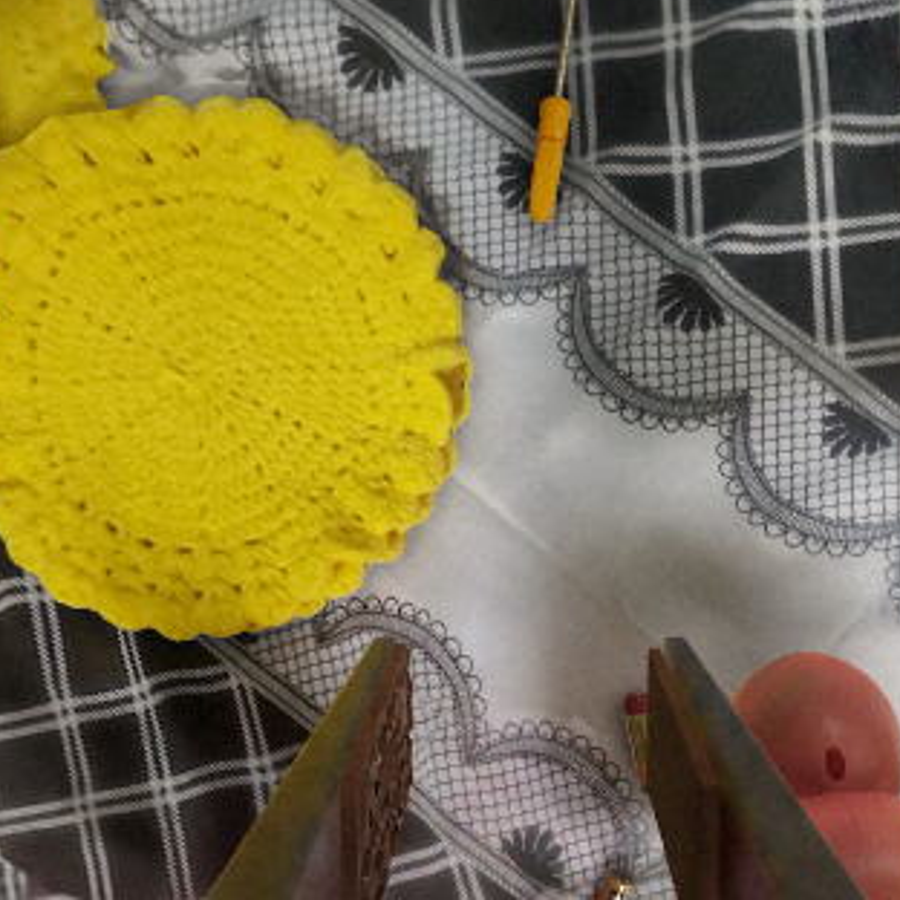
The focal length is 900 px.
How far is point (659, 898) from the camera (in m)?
0.46
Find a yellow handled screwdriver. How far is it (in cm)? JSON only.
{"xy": [552, 128], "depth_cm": 44.0}
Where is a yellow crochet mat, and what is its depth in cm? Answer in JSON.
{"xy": [275, 382], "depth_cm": 46.4}
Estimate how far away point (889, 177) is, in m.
0.44
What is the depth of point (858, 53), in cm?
43.8
